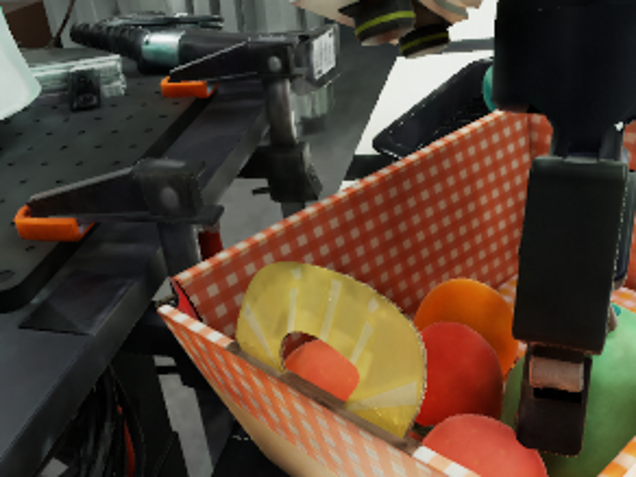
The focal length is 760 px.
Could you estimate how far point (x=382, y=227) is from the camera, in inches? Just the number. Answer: 15.3
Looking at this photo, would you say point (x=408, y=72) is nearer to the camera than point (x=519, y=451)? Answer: Nope.
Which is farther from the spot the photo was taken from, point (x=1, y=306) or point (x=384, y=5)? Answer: point (x=1, y=306)
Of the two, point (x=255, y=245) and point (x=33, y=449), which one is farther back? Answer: point (x=255, y=245)
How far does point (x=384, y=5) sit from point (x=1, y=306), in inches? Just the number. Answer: 8.4
